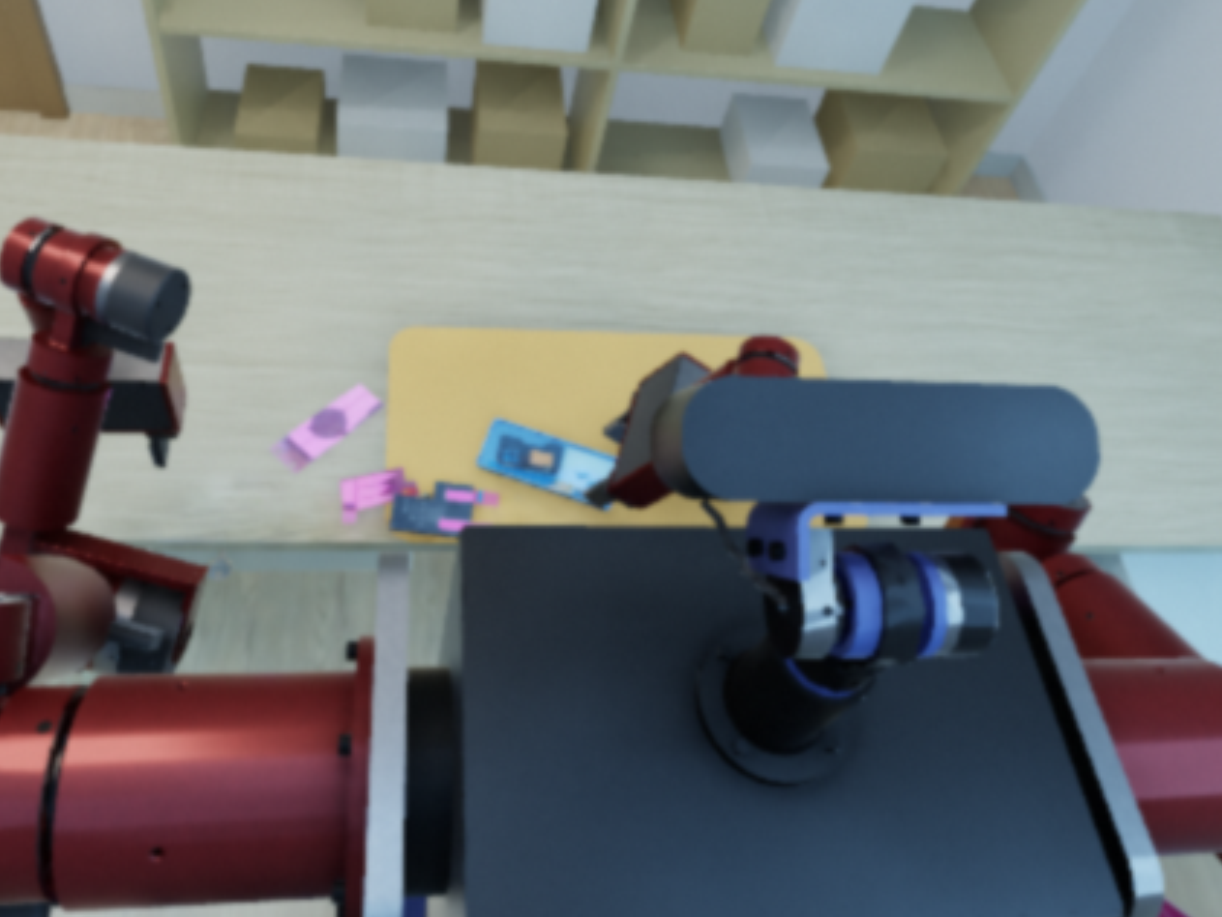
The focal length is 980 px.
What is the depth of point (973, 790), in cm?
43.9
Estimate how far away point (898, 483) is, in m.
0.34
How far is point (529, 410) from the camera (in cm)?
119.8
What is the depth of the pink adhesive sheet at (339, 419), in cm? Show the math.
Actual size: about 13.4 cm
Edges: (281, 461), (374, 395)
Apparent size = sqrt((374 - 281)^2 + (461 - 395)^2) = 114 px
Depth = focal length * actual size / apparent size = 980 * 13.4 / 114 = 115.2 cm
